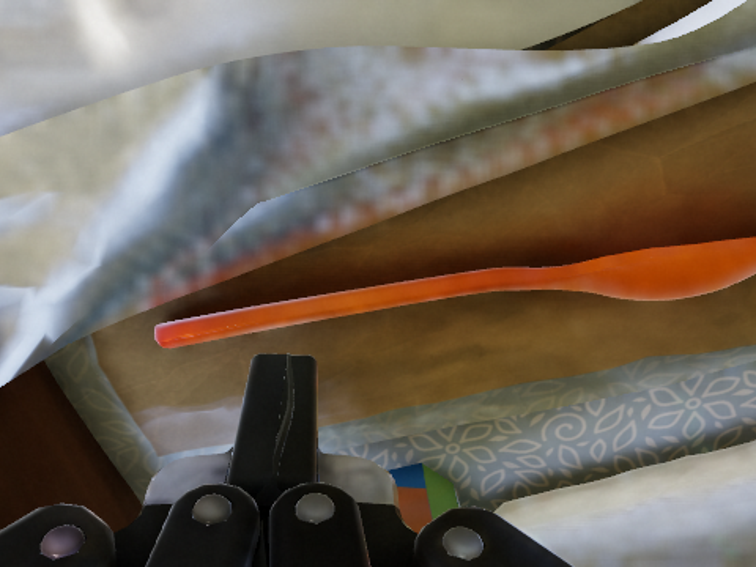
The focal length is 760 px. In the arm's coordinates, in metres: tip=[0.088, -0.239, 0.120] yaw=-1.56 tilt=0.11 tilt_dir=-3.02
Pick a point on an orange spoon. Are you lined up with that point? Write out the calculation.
Orange spoon: pixel (728, 259)
Going straight down, the gripper lands at: (294, 254)
Gap right in the image ≈ 0.097 m
Gap up in the image ≈ 0.010 m
Image right, in the arm's axes = (cos(yaw), sin(yaw)) = (cos(-1.56), sin(-1.56)) = (0.011, -1.000)
Image up, in the arm's axes = (-sin(yaw), cos(yaw)) = (1.000, 0.011)
Move = gap right * image right + gap up * image up = 0.097 * (0.011, -1.000) + 0.010 * (1.000, 0.011) = (0.011, -0.097) m
New position = tip + move = (0.088, -0.239) + (0.011, -0.097) = (0.099, -0.336) m
Length of the move = sqrt(0.011^2 + (-0.097)^2) = 0.098 m
Lined up (within 0.02 m)? 0.098 >= 0.02, so no
